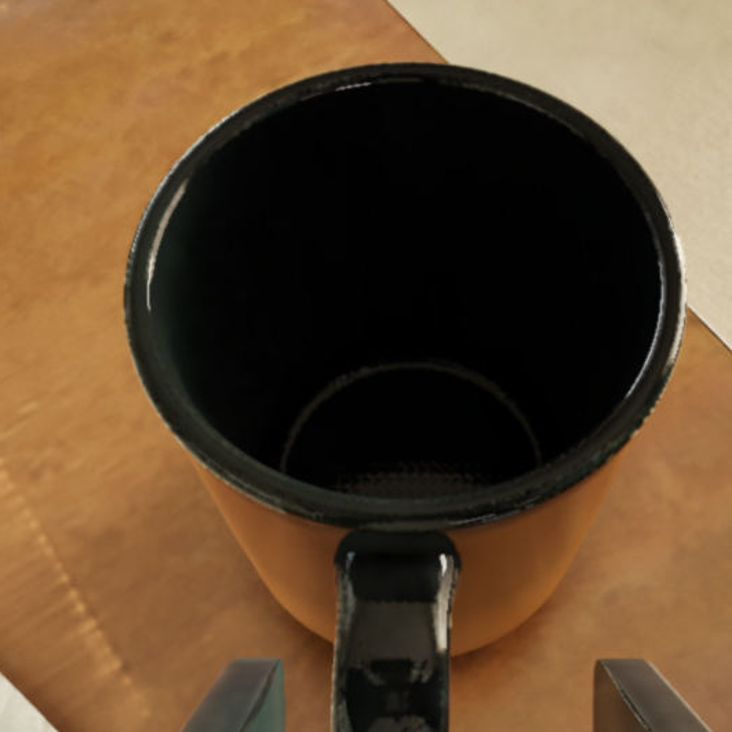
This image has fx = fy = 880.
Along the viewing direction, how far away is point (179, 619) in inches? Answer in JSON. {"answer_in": 8}
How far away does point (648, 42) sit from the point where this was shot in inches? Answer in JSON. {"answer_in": 55}
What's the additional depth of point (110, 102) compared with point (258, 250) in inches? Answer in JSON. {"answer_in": 5}
